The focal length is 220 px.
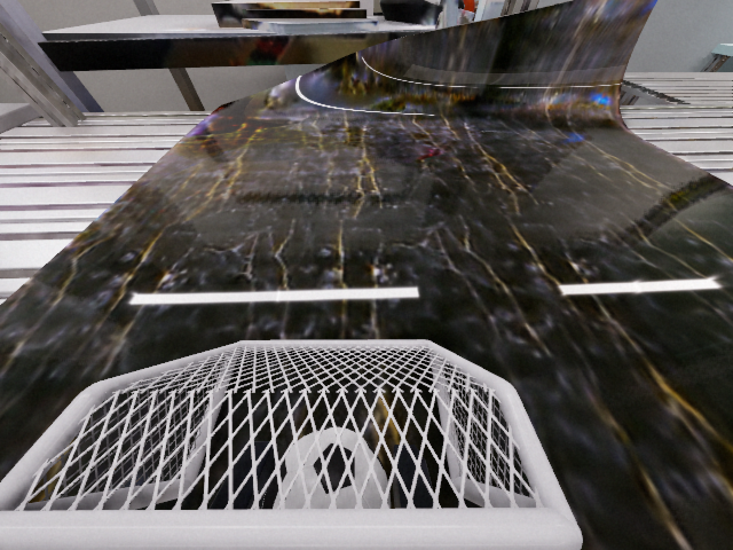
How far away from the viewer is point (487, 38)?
289 mm

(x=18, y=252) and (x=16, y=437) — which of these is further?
(x=18, y=252)

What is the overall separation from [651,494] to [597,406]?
0.03 meters

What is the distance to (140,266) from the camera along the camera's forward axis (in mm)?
164

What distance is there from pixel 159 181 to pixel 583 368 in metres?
0.38

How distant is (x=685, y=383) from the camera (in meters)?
0.12

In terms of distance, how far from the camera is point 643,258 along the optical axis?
0.560 feet

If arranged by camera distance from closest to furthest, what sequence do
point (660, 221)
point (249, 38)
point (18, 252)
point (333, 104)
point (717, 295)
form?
point (717, 295), point (18, 252), point (660, 221), point (333, 104), point (249, 38)

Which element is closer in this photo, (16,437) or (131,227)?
(16,437)

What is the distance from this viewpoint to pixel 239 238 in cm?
18.2

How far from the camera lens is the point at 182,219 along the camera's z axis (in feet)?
0.64

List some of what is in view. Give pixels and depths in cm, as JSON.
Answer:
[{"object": "white soccer goal", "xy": [44, 520], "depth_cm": 3.9}]

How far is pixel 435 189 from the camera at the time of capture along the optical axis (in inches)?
8.89

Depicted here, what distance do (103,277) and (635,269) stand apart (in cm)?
37.9

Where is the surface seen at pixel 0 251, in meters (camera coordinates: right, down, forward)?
(-0.283, -0.018, 0.174)

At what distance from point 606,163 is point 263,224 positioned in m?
0.38

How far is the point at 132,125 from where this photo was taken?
0.33 metres

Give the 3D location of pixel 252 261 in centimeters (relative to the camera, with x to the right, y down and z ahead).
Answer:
(-8.5, -1.0, 16.7)
